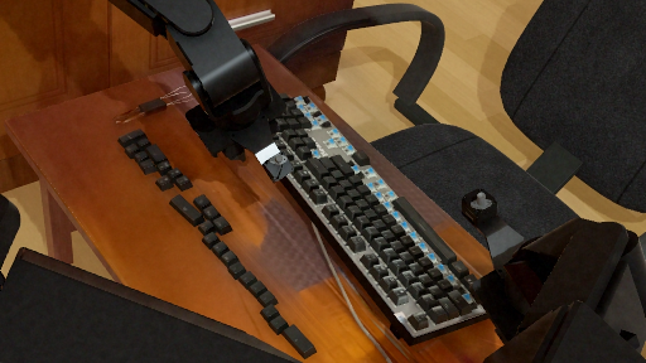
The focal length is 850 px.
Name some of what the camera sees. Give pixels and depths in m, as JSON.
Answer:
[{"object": "black space bar keycap", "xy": [423, 224], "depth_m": 1.059}, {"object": "silver cupboard handle", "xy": [269, 15], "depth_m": 1.405}]

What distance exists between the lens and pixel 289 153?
43.15 inches

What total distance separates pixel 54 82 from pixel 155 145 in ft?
0.745

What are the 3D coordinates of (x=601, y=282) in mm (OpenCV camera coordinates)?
(192, 70, 583)

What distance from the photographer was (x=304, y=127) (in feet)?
3.834

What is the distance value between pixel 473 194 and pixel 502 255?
63 mm

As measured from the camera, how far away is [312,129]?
46.55 inches

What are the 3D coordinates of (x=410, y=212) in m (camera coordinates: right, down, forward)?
(0.111, 0.039, 1.073)

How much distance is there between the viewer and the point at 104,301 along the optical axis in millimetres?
380

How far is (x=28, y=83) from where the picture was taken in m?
1.217

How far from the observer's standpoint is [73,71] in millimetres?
1250

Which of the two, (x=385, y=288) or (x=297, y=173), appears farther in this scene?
(x=297, y=173)

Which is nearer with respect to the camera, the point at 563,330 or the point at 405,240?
the point at 563,330

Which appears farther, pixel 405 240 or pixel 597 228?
pixel 405 240

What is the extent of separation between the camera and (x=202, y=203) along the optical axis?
1.066m

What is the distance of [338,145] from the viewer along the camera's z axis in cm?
116.9

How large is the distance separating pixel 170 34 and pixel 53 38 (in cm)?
40.6

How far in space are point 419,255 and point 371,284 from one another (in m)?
0.081
